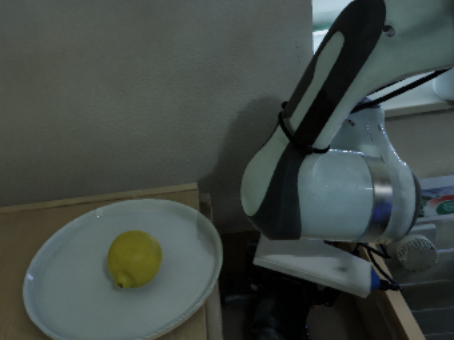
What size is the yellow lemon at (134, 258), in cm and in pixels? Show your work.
True span ≈ 6.8 cm
Opposite edges: (134, 231), (134, 287)
Apparent span = 287 − 231 = 56 px
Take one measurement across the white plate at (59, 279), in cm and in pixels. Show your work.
True span ≈ 26.3 cm
Opposite edges: (25, 307), (221, 242)
Apparent span = √((221 − 25)² + (307 − 242)²) = 206 px
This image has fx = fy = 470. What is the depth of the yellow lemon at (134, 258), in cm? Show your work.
Distance from the camera = focal length × true span ÷ apparent span = 470 × 6.8 ÷ 56 = 57.1 cm
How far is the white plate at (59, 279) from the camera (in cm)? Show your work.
Distance from the camera = focal length × true span ÷ apparent span = 470 × 26.3 ÷ 206 = 60.0 cm
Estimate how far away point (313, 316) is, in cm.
72.2
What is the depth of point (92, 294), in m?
0.591
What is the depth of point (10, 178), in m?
0.894
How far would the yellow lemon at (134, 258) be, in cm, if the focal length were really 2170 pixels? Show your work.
Distance from the camera = focal length × true span ÷ apparent span = 2170 × 6.8 ÷ 56 = 263.5 cm
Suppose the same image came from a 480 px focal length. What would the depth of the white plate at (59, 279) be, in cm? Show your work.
Distance from the camera = focal length × true span ÷ apparent span = 480 × 26.3 ÷ 206 = 61.3 cm
